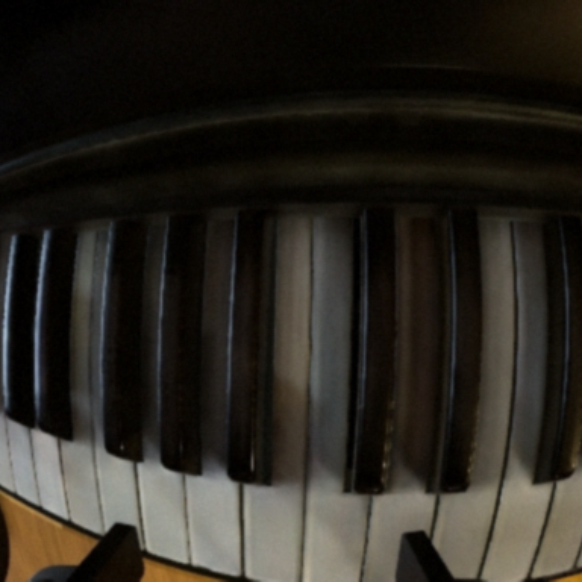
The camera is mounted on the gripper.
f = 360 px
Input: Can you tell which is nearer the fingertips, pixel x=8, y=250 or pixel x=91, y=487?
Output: pixel x=91, y=487
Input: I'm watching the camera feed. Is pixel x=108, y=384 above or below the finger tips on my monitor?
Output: above
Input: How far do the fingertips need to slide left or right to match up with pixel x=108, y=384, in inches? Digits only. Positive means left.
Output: 2.4
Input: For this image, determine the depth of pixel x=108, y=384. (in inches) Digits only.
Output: 4.8
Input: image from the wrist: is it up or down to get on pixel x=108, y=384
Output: up
